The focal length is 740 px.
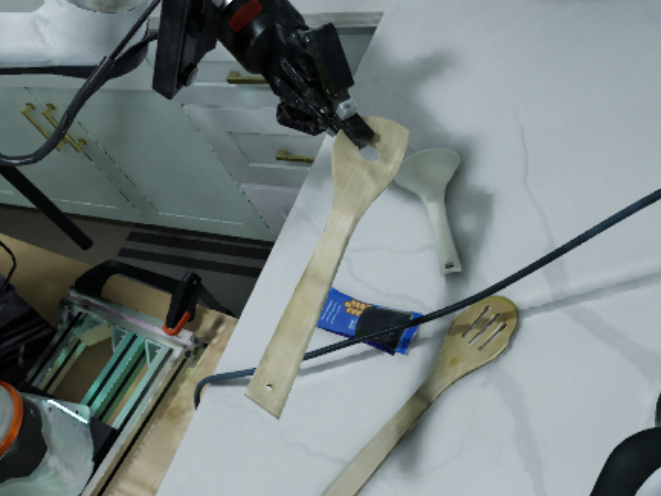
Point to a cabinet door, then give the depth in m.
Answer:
(183, 196), 1.985 m

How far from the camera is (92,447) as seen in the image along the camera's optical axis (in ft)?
3.40

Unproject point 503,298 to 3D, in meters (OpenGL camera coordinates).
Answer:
(0.181, -0.053, -0.770)

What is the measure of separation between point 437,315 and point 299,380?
0.593 feet

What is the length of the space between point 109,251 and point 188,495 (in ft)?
5.74

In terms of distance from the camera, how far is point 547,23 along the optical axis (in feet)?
3.24

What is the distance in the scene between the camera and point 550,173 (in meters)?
0.85

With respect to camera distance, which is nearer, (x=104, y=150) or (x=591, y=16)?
(x=591, y=16)

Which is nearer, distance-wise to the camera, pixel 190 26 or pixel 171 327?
pixel 190 26

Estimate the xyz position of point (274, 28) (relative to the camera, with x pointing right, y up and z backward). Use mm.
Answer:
(-50, 197, -666)

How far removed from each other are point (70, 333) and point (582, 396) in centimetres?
81.5

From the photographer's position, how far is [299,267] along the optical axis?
899 millimetres

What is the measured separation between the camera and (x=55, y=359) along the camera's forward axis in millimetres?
1165

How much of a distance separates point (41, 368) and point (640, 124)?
935 mm

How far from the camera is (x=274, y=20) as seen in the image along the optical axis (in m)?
0.67

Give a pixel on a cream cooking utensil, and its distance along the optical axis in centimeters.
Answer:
[426,173], 87.8 centimeters

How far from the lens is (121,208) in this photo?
2200 mm

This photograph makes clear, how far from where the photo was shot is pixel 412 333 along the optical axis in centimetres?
78.5

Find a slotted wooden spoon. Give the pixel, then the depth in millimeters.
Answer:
[364,464], 721 millimeters

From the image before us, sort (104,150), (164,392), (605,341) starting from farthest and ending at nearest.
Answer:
1. (104,150)
2. (164,392)
3. (605,341)
